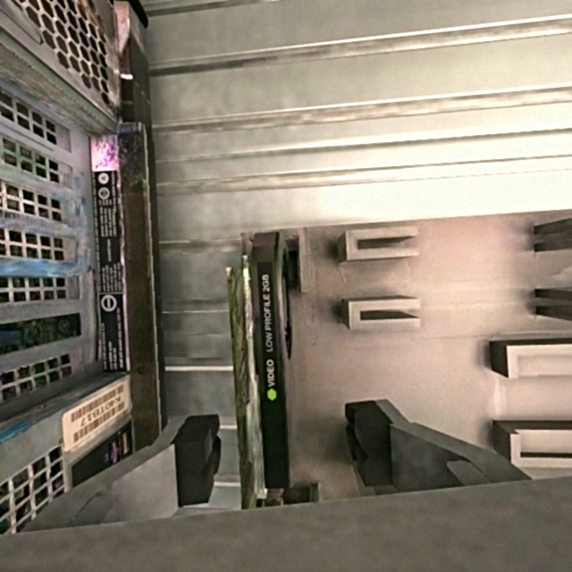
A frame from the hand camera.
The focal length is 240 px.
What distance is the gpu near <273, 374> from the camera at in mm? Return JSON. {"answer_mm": 76}
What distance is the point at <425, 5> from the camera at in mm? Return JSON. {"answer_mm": 148}
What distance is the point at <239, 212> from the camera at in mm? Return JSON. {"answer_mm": 159}
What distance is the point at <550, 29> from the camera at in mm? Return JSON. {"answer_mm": 152}
